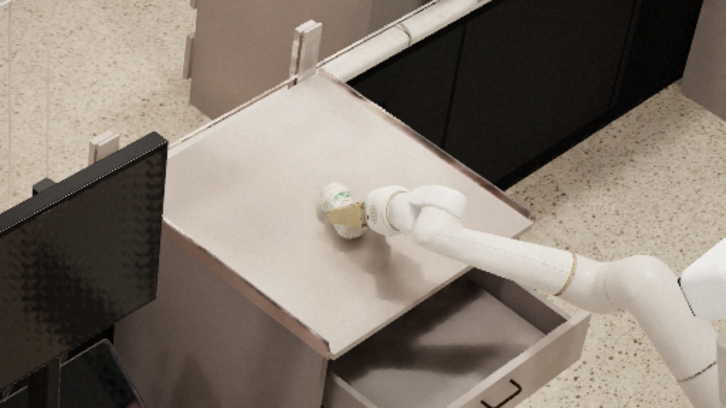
Measured from the camera, the farther of pixel x=596, y=238 and pixel x=229, y=149 is pixel x=596, y=238.
Measured from the camera, the closer of pixel x=698, y=36 and pixel x=182, y=237 is pixel x=182, y=237.
Looking through the camera, pixel x=108, y=398 is about 4.1 m away.
The range from the camera to pixel x=312, y=33 is 4.6 m.
The depth of pixel x=426, y=214 is 4.1 m.
A straight line from pixel x=698, y=36 to pixel x=426, y=214 would be 2.1 m long.
